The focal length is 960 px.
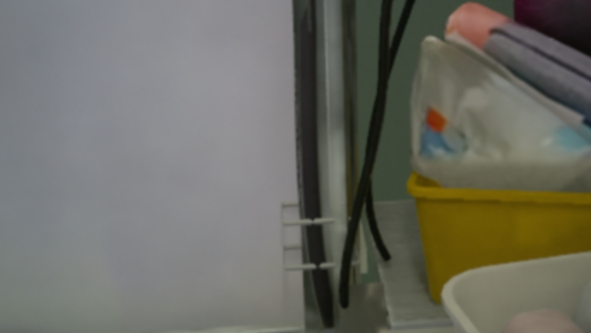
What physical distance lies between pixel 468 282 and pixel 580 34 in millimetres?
189

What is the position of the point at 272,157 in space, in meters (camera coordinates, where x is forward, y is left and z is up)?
(0.599, 0.014, 0.005)

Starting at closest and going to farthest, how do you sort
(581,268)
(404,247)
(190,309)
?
(581,268)
(190,309)
(404,247)

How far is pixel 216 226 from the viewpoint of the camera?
616 mm

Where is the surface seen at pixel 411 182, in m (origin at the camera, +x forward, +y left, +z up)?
(0.606, -0.073, -0.010)

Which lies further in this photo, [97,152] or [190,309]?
[190,309]

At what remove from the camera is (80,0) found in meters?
0.56

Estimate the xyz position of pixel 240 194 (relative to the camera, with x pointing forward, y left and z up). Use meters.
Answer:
(0.608, 0.035, -0.018)

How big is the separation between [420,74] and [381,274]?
0.528ft

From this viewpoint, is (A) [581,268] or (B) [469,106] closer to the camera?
(A) [581,268]

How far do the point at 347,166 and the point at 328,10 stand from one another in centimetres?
9.3

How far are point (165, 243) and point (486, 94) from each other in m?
0.22

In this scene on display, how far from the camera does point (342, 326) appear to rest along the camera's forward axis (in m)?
0.58

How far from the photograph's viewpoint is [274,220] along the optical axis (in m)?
0.62

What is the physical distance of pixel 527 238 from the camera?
23.28 inches

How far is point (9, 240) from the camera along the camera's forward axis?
1.994ft

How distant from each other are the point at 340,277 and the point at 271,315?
0.09 meters

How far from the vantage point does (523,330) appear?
18.97 inches

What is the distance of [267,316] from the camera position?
651 mm

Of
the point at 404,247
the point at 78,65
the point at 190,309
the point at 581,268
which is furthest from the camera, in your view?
the point at 404,247

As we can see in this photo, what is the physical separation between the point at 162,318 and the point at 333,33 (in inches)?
9.12

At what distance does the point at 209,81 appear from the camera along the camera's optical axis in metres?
0.58
